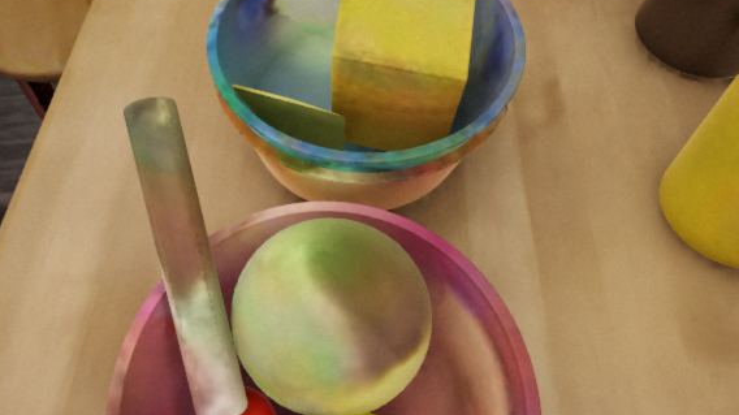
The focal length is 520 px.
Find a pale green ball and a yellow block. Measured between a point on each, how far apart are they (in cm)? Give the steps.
Pale green ball: at (344, 277), depth ~ 14.3 cm
Yellow block: at (393, 107), depth ~ 20.1 cm
Offset across the image ~ 6.1 cm
Depth offset = 20.1 - 14.3 = 5.8 cm
Total distance = sqrt(offset across the image**2 + depth offset**2) = sqrt(6.1**2 + 5.8**2) = 8.4 cm
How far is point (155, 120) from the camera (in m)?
0.151
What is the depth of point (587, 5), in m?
0.294
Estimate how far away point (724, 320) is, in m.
0.205
